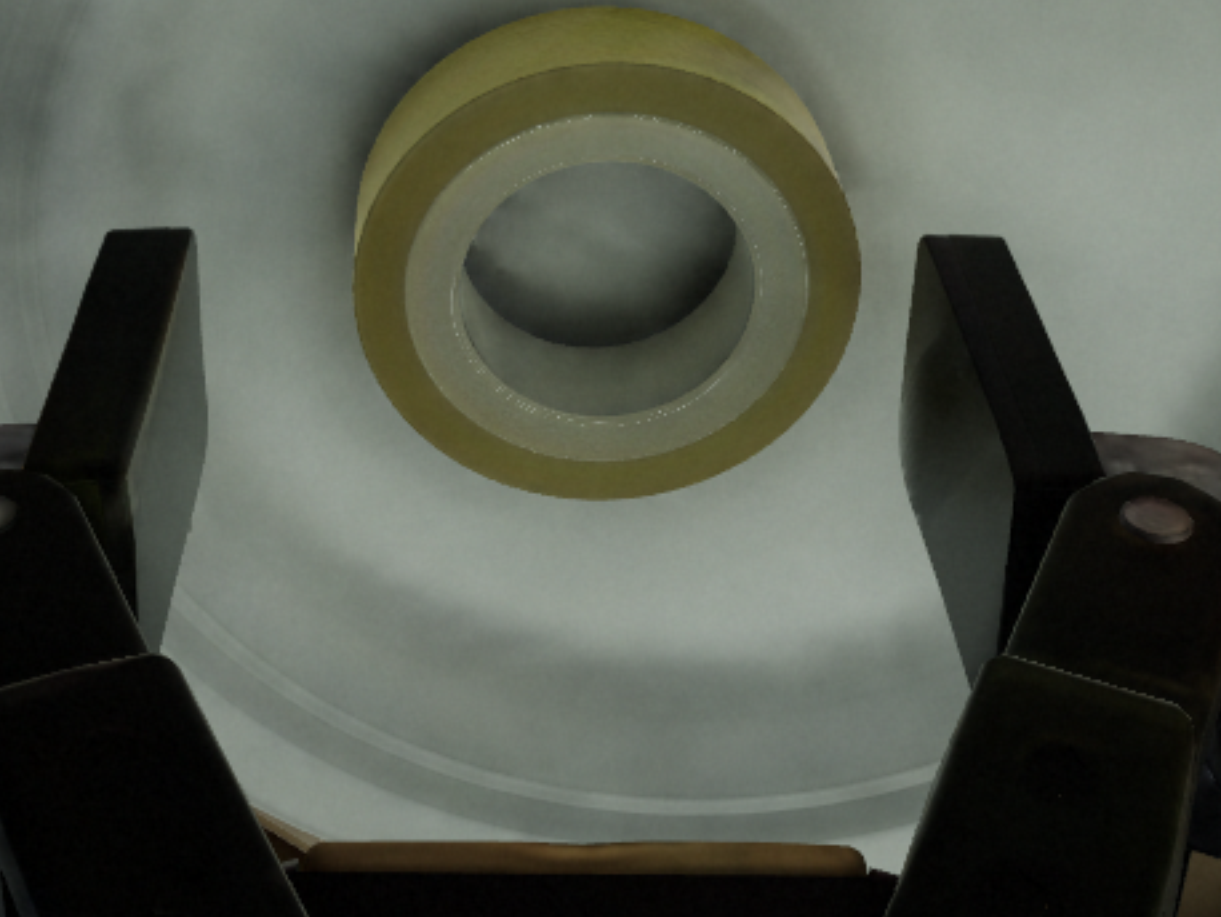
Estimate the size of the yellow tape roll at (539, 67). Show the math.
Actual span ~ 4.5 cm
Opposite edges: (354, 253), (860, 253)
Span in pixels = 860 - 354 = 506 px
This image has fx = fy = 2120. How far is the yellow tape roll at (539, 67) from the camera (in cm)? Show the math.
Distance from the camera = focal length * actual span / span in pixels = 2120 * 4.5 / 506 = 18.9 cm
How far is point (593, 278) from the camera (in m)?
0.20
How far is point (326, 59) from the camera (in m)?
0.19
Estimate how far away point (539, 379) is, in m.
0.20
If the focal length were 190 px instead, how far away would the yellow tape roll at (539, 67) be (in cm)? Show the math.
Distance from the camera = focal length * actual span / span in pixels = 190 * 4.5 / 506 = 1.7 cm
